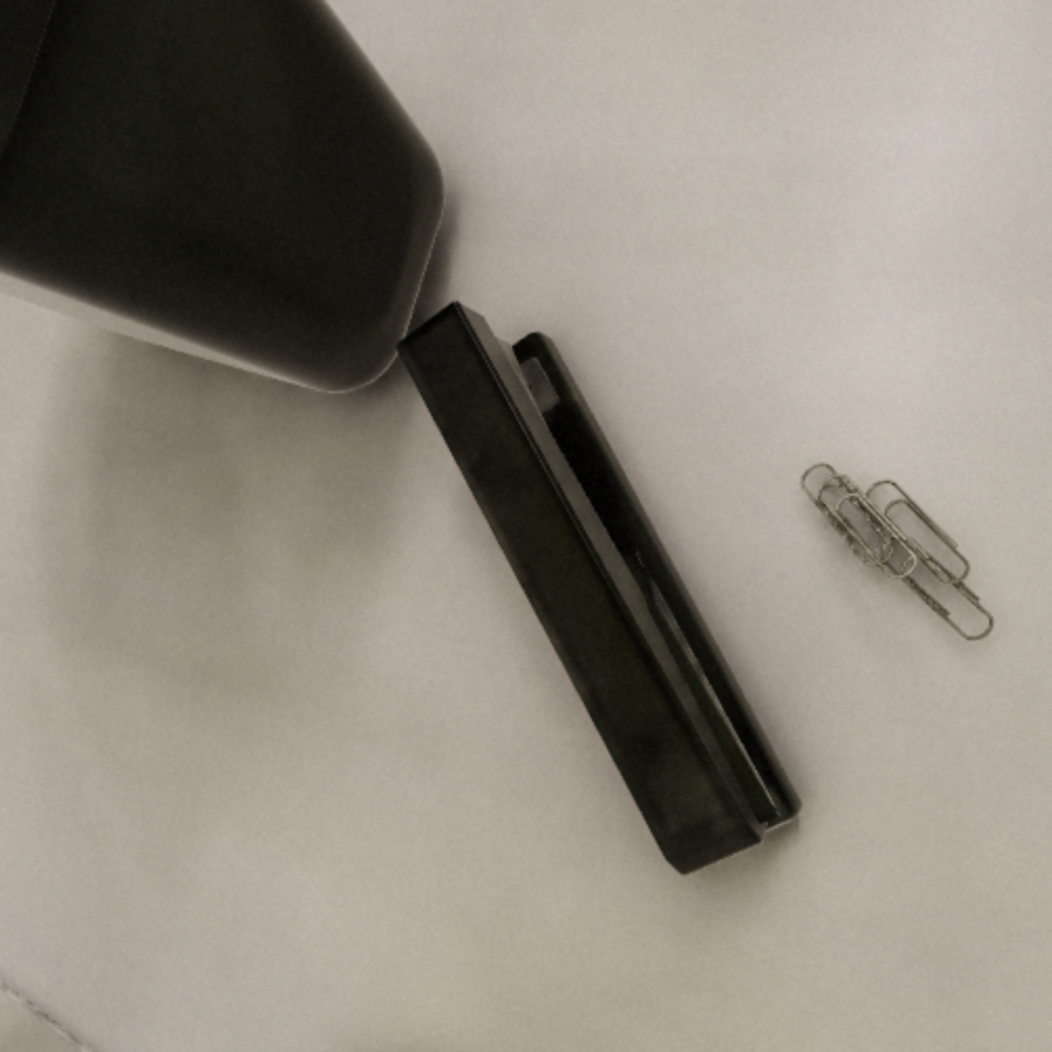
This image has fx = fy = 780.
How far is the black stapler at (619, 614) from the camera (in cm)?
20.1
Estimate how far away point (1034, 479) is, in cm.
20.7
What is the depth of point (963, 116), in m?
0.226
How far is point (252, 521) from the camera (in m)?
0.312
